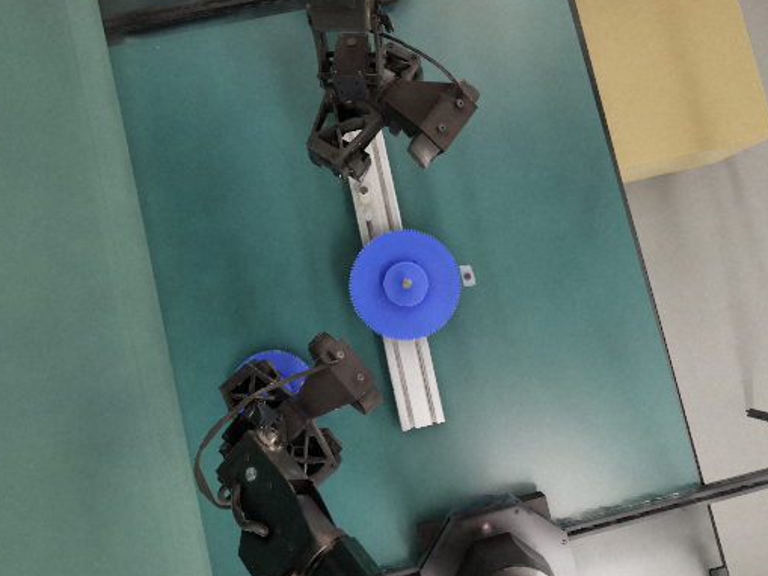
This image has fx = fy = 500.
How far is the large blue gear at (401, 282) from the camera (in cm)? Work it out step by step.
Actual size ≈ 14.8 cm
Edge pixels: (356, 260), (454, 309)
Size in pixels = √((454 − 356)² + (309 − 260)²) = 110 px
Depth = focal length × actual size / size in pixels = 500 × 14.8 / 110 = 67.3 cm
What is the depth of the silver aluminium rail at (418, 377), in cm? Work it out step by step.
Actual size ≈ 5.9 cm
Edge pixels: (392, 383), (434, 374)
Size in pixels = √((434 − 392)² + (383 − 374)²) = 43 px
Depth = focal length × actual size / size in pixels = 500 × 5.9 / 43 = 68.6 cm
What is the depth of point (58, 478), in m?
0.459
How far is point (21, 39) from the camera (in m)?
0.562
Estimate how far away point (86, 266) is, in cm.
58.7
